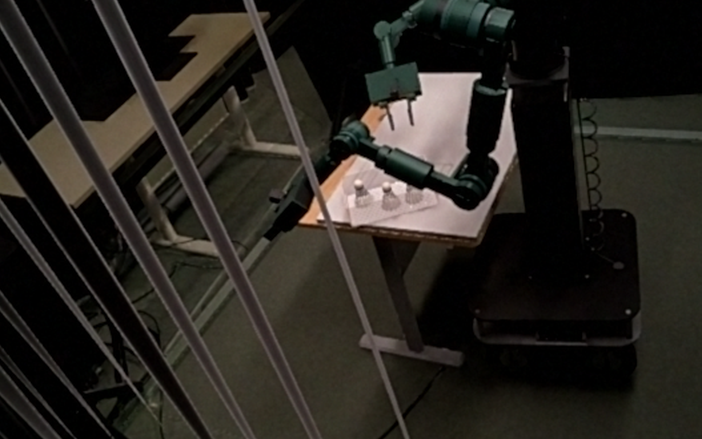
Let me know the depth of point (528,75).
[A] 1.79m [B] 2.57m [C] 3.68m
[A] 1.79m
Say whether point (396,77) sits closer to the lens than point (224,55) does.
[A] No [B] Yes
[B] Yes
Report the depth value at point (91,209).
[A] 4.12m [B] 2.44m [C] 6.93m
[B] 2.44m
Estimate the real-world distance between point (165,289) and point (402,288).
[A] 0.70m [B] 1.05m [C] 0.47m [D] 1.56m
[D] 1.56m
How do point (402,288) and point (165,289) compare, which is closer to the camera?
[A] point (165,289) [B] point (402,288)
[A] point (165,289)
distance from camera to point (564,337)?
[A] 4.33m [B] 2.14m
[B] 2.14m
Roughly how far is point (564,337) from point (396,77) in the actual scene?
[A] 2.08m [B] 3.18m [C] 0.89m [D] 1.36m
[C] 0.89m
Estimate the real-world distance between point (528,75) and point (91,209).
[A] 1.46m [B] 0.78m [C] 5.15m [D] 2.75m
[A] 1.46m
